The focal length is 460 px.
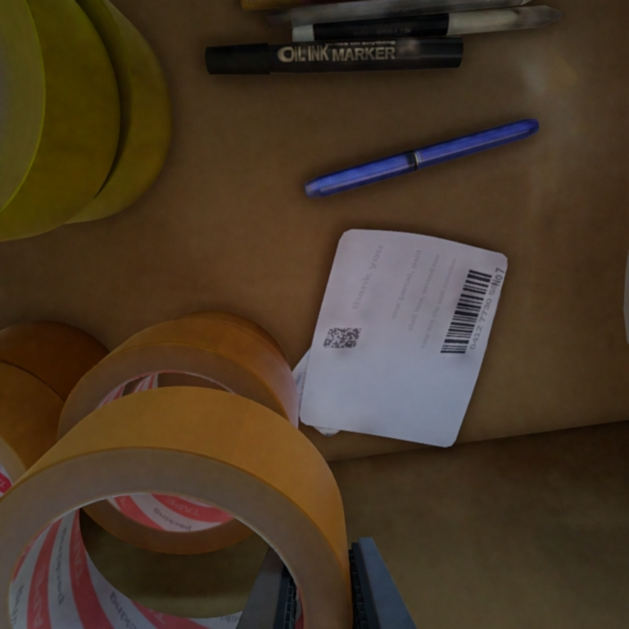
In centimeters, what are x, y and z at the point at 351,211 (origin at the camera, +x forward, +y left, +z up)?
(27.4, -2.2, 6.1)

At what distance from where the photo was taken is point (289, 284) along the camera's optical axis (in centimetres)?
28.5

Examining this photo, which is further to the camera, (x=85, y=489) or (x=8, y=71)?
(x=8, y=71)

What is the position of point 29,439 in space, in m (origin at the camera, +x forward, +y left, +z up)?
(0.202, 0.124, -0.054)

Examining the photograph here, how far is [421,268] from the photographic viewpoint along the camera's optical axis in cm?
27.3

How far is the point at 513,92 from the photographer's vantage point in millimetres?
259

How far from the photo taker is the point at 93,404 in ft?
0.620

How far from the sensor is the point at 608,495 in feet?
0.827

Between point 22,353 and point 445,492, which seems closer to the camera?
point 22,353

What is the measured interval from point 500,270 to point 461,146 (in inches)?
2.96

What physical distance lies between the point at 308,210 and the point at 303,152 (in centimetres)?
3.3

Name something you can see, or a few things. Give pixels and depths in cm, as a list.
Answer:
- yellow tape roll (141, 115): 21.4 cm
- black marker (341, 52): 23.7 cm
- blue pen (360, 171): 25.7 cm

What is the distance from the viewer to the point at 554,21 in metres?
0.250

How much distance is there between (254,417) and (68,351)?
0.582 ft

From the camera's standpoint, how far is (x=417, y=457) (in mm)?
303

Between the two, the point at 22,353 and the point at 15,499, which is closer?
the point at 15,499

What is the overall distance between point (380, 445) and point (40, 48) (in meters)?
0.273

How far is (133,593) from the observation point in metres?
0.232
